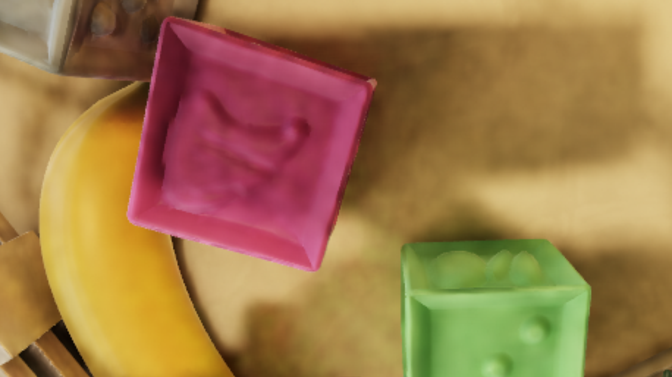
How far should the jaws open to grab the pink block @ x=272, y=145 (centimeters)?
5.3 cm

Report the point-to-point distance between the green block @ x=518, y=297 and the pink block @ x=272, y=145. Answer in centimeters.
8.0 cm

Along the viewing direction, how far away is the green block @ x=518, y=297 (centimeters)?
18.4 cm

